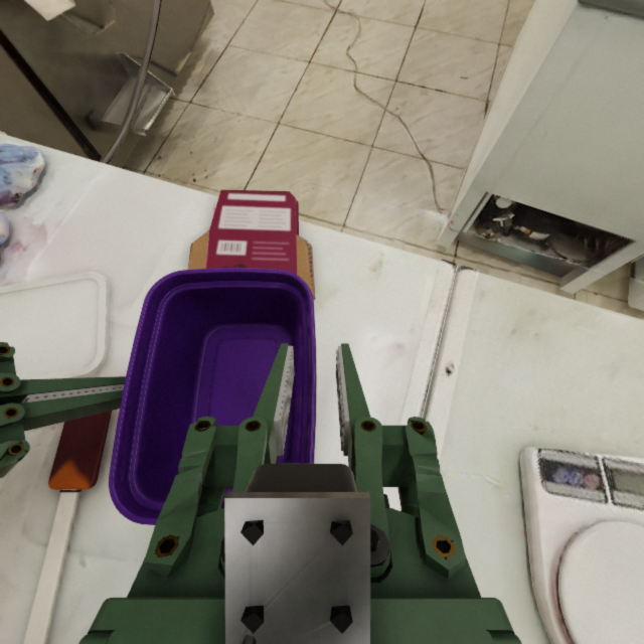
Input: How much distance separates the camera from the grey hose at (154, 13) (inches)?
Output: 48 inches
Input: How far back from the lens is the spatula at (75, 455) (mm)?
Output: 321 millimeters
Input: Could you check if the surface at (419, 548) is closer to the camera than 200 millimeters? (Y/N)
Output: Y
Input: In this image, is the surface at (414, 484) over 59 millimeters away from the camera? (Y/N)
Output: Y
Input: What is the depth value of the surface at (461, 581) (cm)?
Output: 8 centimeters
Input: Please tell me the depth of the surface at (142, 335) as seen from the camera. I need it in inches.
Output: 9 inches
